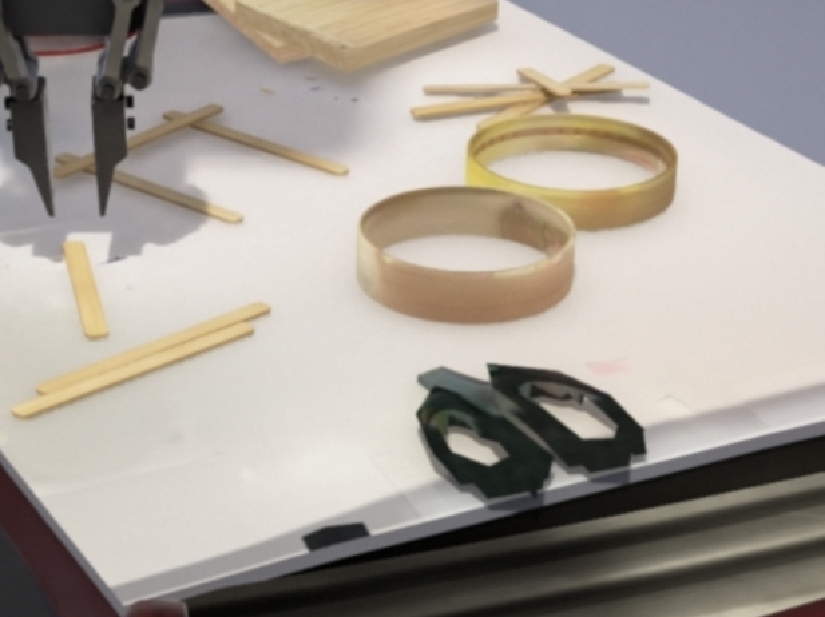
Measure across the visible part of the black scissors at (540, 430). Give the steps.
True span ≈ 8.0 cm
Opposite edges: (422, 430), (644, 430)
Span in the image = 644 − 422 = 222 px
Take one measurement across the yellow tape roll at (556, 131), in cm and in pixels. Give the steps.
True span ≈ 9.3 cm
Opposite edges: (465, 161), (675, 180)
Span in the image = √((675 − 465)² + (180 − 161)²) = 211 px
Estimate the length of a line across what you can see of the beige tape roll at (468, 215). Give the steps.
True span ≈ 8.9 cm
Opposite edges: (357, 251), (574, 258)
Span in the image = √((574 − 357)² + (258 − 251)²) = 217 px
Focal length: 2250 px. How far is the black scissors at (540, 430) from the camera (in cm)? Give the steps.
Depth = focal length × true span / span in the image = 2250 × 8.0 / 222 = 81.1 cm
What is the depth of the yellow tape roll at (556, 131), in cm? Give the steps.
Depth = focal length × true span / span in the image = 2250 × 9.3 / 211 = 99.2 cm
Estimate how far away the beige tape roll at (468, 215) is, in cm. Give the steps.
Depth = focal length × true span / span in the image = 2250 × 8.9 / 217 = 92.3 cm
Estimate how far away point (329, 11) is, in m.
1.180
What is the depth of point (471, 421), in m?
0.814
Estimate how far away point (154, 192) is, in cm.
101.1
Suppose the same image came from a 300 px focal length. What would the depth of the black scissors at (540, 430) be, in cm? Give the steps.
Depth = focal length × true span / span in the image = 300 × 8.0 / 222 = 10.8 cm
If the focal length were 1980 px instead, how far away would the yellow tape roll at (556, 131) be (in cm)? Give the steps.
Depth = focal length × true span / span in the image = 1980 × 9.3 / 211 = 87.3 cm
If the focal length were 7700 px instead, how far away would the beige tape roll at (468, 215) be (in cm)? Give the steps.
Depth = focal length × true span / span in the image = 7700 × 8.9 / 217 = 315.8 cm
